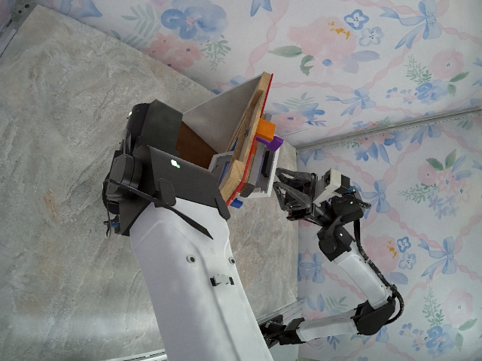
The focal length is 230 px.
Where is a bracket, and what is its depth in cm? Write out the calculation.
Location: (262, 131)
Endpoints: (256, 126), (274, 133)
Size in pixels = √((274 − 256)² + (133 − 126)²) = 19 px
True size ≈ 2.8 cm
Distance = focal length × true size ÷ size in pixels = 230 × 2.8 ÷ 19 = 33.9 cm
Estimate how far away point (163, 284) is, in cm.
12.4
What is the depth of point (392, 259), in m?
0.746
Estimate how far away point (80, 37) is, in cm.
34.8
